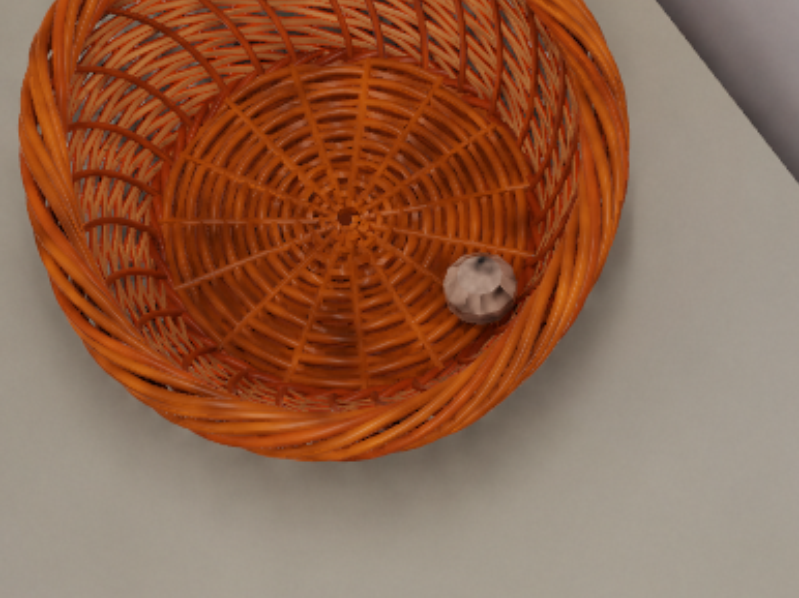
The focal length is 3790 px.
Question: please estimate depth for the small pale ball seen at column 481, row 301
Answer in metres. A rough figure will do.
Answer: ~1.7 m

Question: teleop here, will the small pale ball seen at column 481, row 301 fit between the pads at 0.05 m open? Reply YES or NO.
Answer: YES

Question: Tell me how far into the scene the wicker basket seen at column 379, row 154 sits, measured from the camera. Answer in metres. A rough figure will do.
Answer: ~1.7 m

